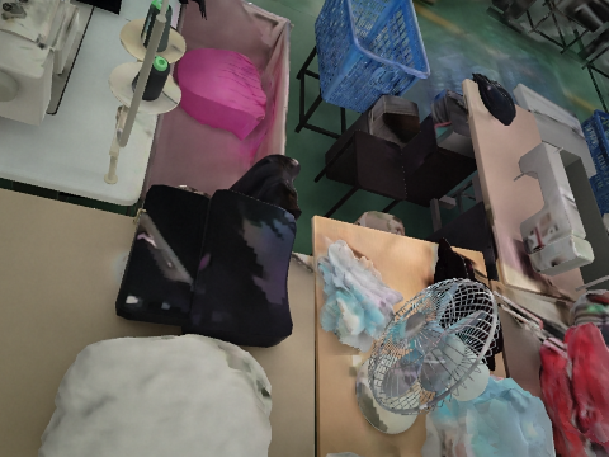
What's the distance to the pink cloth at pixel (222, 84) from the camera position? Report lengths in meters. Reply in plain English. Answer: About 1.73 m from the camera.
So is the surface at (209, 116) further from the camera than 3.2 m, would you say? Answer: No.
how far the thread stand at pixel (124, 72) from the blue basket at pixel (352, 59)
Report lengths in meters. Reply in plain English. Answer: Roughly 1.29 m.
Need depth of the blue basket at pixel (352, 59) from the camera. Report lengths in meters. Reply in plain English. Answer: About 2.12 m.
